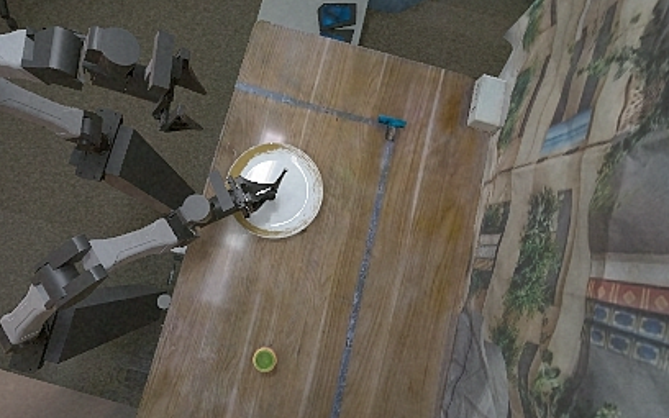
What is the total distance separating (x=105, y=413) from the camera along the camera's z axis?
147.6 centimetres

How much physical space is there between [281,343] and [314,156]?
1.664ft

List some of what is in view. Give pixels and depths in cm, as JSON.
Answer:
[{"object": "white box", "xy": [491, 107], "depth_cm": 111.1}]

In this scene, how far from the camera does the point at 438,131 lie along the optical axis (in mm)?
1125

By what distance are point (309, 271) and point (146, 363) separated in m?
1.184

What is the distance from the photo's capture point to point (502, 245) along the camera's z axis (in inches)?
35.85

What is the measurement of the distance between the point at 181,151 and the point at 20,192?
81.0 centimetres

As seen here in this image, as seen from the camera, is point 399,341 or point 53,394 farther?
point 53,394

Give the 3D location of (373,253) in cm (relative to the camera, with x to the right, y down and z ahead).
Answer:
(9.2, 12.0, 103.5)

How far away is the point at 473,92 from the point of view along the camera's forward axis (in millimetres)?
1164

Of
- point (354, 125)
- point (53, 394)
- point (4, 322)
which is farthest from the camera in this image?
point (53, 394)

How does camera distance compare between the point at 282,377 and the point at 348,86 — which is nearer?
the point at 282,377

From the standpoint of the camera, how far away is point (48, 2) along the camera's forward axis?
184.0 centimetres

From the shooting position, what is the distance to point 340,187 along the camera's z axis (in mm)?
1049

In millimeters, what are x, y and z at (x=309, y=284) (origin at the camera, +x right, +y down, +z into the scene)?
(-77, 200, 991)

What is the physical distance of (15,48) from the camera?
1.664 ft

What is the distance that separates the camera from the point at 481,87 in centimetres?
111.7

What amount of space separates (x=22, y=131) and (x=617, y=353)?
2.350 metres
